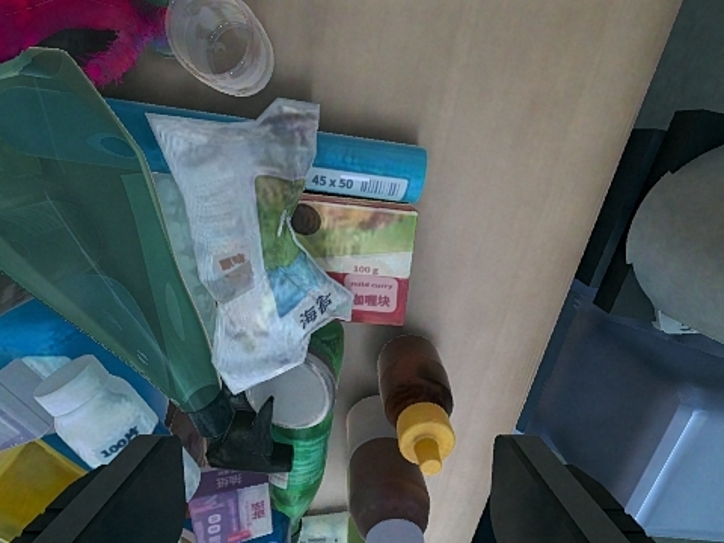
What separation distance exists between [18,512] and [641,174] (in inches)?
20.50

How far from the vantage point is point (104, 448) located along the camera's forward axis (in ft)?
0.790

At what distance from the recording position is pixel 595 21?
0.285 meters

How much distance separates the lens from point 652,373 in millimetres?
420

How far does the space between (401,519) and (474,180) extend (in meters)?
0.263

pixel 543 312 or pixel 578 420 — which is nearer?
pixel 543 312

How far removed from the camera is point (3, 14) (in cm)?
15.9

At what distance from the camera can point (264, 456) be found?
0.303 m

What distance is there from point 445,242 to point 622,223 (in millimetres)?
156

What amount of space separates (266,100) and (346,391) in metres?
0.275

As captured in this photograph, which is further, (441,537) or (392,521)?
(441,537)

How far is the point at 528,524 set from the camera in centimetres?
6.2

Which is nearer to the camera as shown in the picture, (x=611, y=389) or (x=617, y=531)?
(x=617, y=531)

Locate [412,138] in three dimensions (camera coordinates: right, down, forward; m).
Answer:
(0.039, -0.106, 0.305)

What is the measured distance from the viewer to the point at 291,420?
297 mm

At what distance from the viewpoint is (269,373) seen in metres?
0.268

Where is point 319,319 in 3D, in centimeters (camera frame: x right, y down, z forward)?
(-3.2, 3.5, 27.9)
